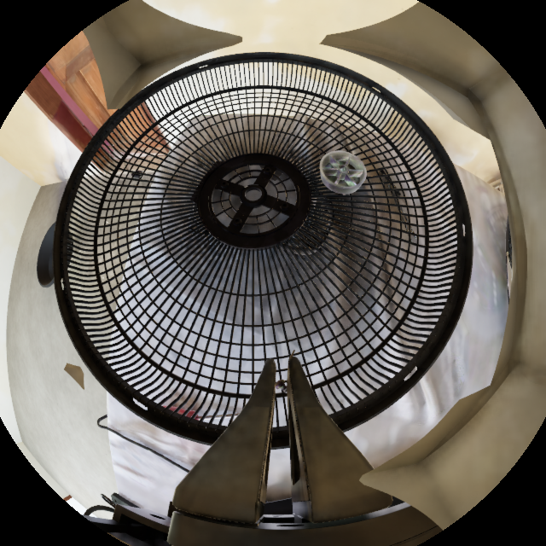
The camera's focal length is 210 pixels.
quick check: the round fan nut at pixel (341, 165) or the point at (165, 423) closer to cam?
The point at (165, 423)

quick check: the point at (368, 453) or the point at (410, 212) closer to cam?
The point at (368, 453)

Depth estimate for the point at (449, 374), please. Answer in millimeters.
186 mm

